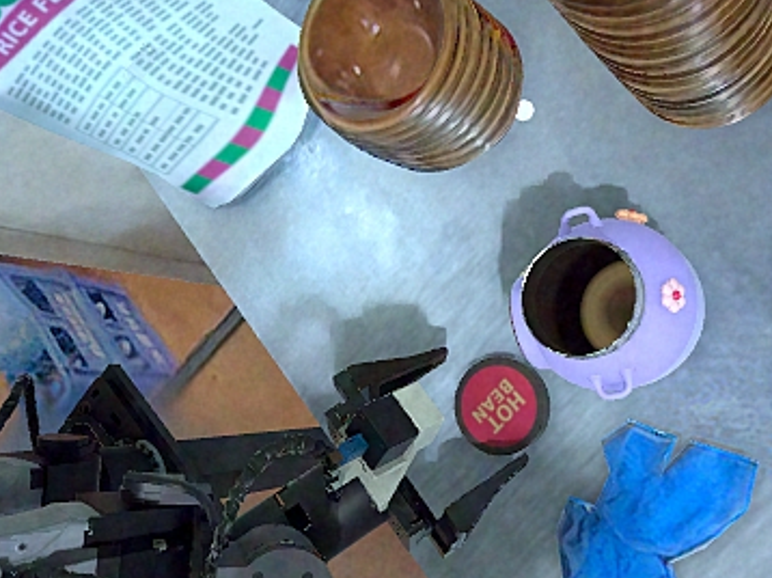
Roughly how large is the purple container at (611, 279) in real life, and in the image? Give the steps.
True span ≈ 10.2 cm
Opposite edges: (560, 375), (661, 235)
Apparent span = √((661 − 560)² + (375 − 235)²) = 173 px
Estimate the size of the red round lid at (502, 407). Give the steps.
True span ≈ 6.9 cm
Opposite edges: (502, 358), (502, 454)
Apparent span = 454 − 358 = 96 px
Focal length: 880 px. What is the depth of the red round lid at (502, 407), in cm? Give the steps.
Distance = focal length × true span ÷ apparent span = 880 × 6.9 ÷ 96 = 63.2 cm
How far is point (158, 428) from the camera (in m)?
0.784
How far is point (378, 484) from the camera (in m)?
0.543
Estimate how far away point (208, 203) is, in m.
0.747
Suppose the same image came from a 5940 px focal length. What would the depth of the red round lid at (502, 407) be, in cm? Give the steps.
Distance = focal length × true span ÷ apparent span = 5940 × 6.9 ÷ 96 = 426.9 cm
